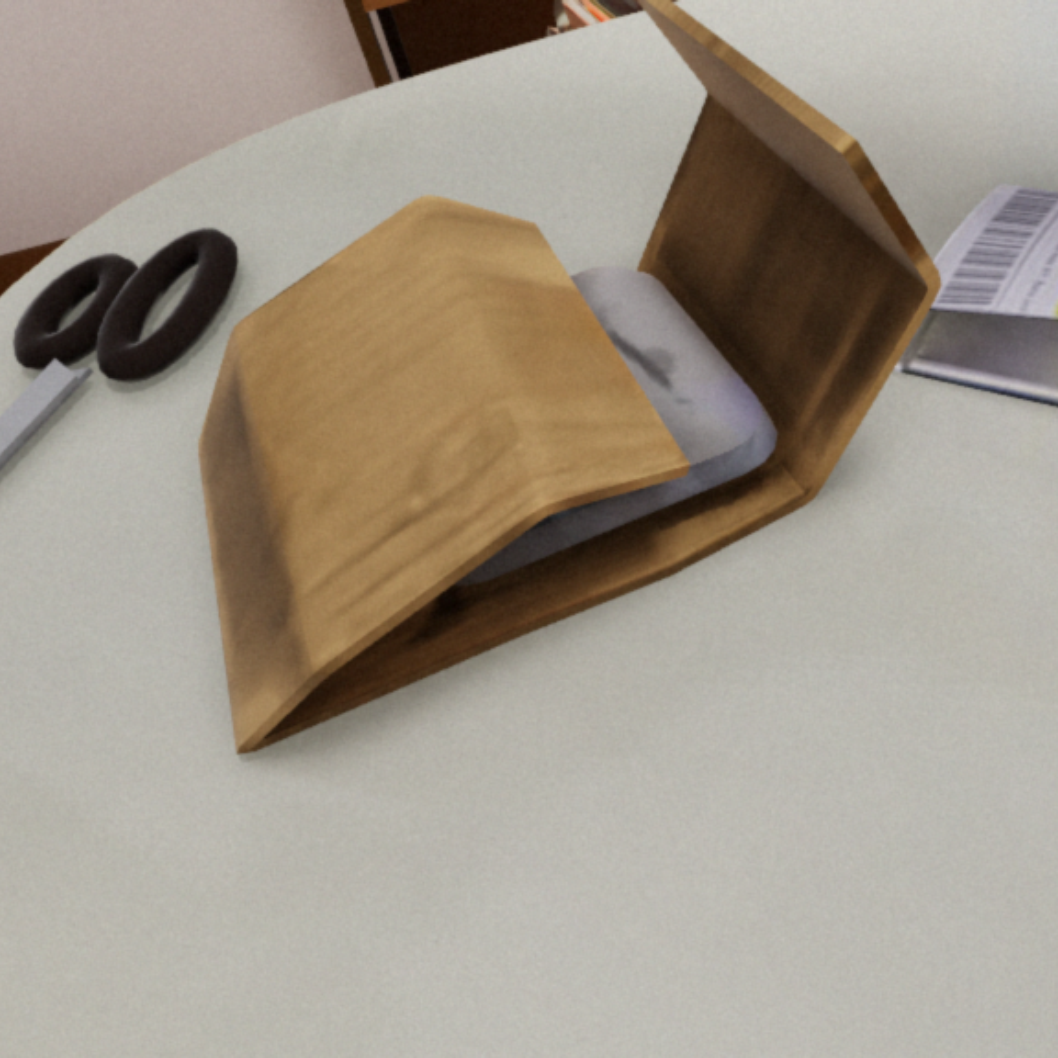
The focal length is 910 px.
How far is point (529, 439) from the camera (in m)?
0.18
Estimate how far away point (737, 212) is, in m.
0.23
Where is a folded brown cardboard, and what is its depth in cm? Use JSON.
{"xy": [326, 553], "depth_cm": 18.5}
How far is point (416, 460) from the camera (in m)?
0.19
